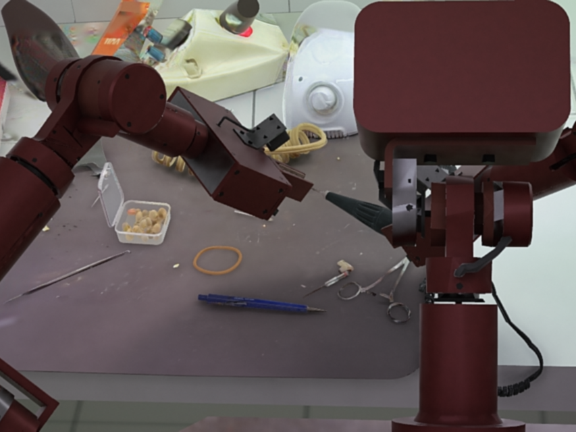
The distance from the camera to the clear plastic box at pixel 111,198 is 4.9 feet.
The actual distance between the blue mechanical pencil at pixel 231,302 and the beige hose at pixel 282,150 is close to 0.7 feet.
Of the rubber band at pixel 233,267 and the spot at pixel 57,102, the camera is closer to the spot at pixel 57,102.
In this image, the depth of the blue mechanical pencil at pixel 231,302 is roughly 4.6 feet.
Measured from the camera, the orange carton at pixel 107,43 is 5.6 feet away.
